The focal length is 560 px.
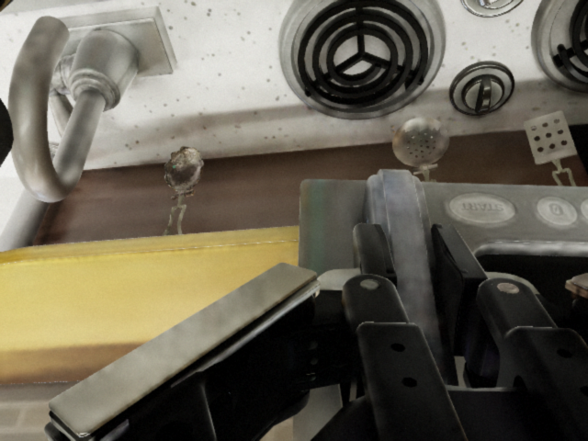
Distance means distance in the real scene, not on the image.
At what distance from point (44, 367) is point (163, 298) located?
125 millimetres

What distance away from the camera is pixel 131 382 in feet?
0.274

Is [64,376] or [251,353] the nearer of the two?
[251,353]

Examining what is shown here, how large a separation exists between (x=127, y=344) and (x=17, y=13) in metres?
0.286

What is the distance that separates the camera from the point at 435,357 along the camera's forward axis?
13.5 centimetres

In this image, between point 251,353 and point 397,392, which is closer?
point 397,392

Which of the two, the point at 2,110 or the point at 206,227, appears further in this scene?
the point at 206,227

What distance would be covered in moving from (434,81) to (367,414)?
43.1 cm

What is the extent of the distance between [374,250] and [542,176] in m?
0.382

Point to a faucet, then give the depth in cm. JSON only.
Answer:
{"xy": [35, 89], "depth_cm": 28.5}

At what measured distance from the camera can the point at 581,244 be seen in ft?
0.664

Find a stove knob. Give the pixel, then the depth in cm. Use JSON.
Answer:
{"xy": [482, 97], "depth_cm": 46.4}

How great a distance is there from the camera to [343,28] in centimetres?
43.7

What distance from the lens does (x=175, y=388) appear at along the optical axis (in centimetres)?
8.8

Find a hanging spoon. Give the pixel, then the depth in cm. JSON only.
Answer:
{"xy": [184, 167], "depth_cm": 46.7}

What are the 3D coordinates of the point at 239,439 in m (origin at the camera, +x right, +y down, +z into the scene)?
(-0.010, 0.042, 0.106)

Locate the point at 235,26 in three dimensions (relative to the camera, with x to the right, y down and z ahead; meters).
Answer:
(-0.046, -0.155, 0.444)

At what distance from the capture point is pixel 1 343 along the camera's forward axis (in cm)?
33.9

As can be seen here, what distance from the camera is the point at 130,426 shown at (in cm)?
8.0

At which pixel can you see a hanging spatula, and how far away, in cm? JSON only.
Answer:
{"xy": [546, 118], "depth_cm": 42.5}

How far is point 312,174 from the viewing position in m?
0.515

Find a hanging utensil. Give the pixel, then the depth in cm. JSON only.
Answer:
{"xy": [434, 125], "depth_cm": 43.7}
